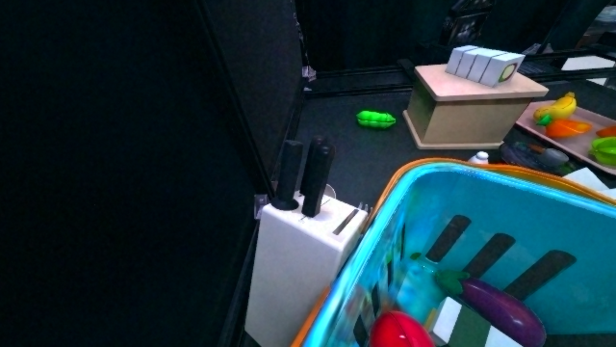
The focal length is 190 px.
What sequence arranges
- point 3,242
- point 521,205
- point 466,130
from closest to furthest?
point 3,242 < point 521,205 < point 466,130

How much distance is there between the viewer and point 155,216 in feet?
0.42

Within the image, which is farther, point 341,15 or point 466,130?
point 341,15

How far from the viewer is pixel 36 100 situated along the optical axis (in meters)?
0.08

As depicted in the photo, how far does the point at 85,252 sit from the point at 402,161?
15.66 inches

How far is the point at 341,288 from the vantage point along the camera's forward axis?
10.8cm

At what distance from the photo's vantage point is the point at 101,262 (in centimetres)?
10.0

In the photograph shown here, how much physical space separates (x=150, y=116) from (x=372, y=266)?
18.2 centimetres

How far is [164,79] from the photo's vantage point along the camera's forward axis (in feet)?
0.45

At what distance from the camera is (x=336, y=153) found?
0.40 metres

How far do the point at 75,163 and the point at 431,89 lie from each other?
0.42m

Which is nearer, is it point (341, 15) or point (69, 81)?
point (69, 81)

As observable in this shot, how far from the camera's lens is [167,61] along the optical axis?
0.462ft

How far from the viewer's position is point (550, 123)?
0.35m

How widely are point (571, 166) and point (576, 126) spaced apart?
0.10 m

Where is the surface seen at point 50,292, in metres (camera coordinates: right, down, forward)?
(-0.111, 0.051, 0.082)

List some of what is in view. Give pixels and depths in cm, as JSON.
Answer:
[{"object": "green toy vegetable", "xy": [373, 116], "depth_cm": 43.1}, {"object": "red toy fruit", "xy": [416, 338], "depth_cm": 14.5}]

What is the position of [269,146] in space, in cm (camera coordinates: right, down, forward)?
(-7.1, -5.1, 35.4)
